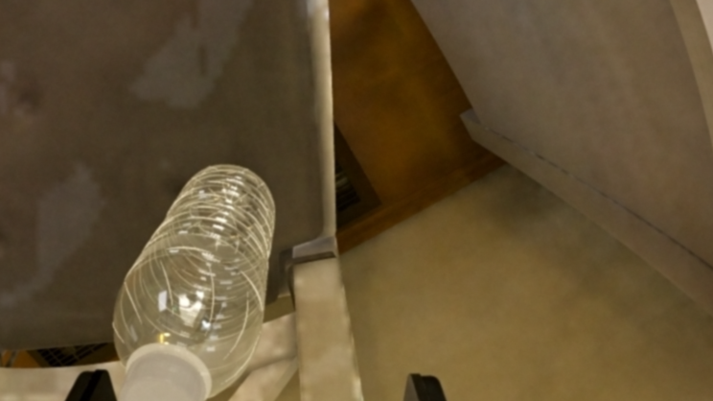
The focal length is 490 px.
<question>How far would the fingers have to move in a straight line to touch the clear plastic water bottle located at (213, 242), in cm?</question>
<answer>10.1cm</answer>
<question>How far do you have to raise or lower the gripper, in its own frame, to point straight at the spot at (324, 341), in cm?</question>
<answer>9.4cm down</answer>
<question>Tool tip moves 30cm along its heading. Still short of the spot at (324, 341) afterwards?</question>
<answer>no</answer>
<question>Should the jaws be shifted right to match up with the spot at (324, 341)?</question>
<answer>yes</answer>
